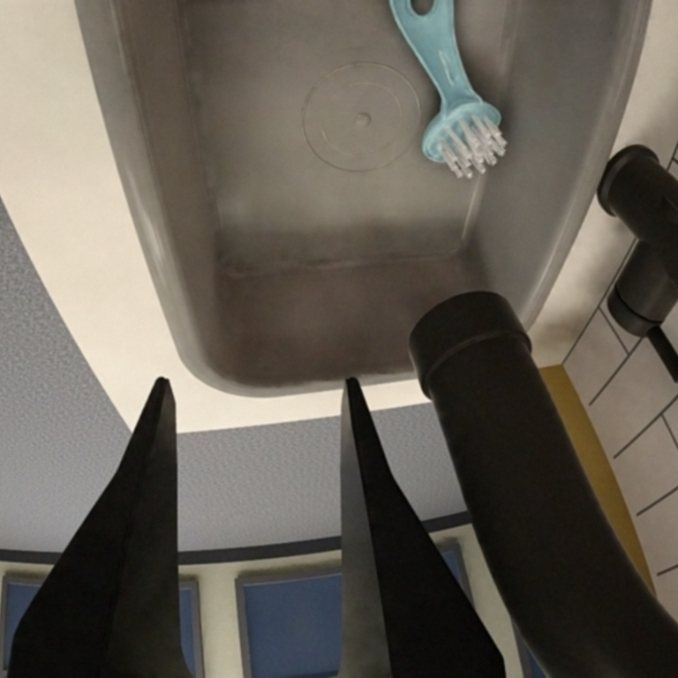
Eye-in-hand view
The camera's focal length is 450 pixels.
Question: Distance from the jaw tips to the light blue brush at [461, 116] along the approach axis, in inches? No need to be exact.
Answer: Approx. 5 in

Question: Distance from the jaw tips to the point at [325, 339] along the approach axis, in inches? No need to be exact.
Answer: Approx. 4 in

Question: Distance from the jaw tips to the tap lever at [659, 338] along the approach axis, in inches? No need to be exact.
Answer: Approx. 1 in

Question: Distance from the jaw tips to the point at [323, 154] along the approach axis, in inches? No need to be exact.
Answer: Approx. 5 in

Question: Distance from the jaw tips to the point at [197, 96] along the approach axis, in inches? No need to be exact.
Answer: Approx. 5 in

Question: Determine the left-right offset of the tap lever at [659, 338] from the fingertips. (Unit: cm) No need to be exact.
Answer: 16 cm to the right

